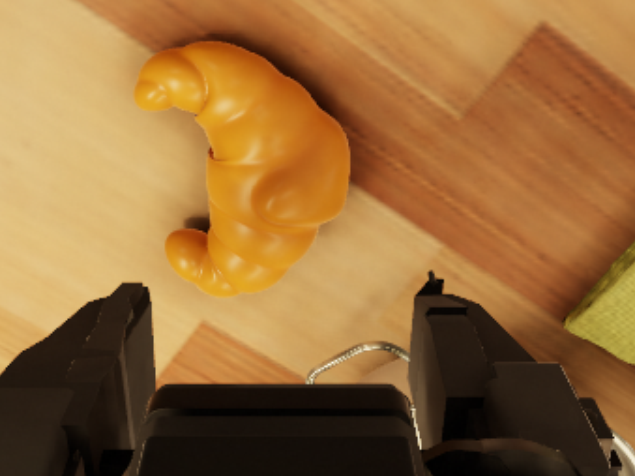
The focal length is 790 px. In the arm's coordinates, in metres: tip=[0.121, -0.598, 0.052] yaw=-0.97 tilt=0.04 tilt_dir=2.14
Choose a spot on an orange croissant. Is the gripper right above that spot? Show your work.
Orange croissant: pixel (259, 145)
Where the gripper would land: (290, 227)
Offset right in the picture ≈ -0.007 m
Offset up in the picture ≈ 0.021 m
Picture right, in the arm's axes = (cos(yaw), sin(yaw)) = (cos(-0.97), sin(-0.97)) = (0.565, -0.825)
Picture up, in the arm's axes = (-sin(yaw), cos(yaw)) = (0.825, 0.565)
Move = offset right · picture right + offset up · picture up = -0.007 · (0.565, -0.825) + 0.021 · (0.825, 0.565) = (0.013, 0.018) m
New position = tip + move = (0.121, -0.598) + (0.013, 0.018) = (0.134, -0.580) m
Length of the move = √(0.013² + 0.018²) = 0.022 m
Lined up (within 0.02 m)? 0.022 ≥ 0.02, so no
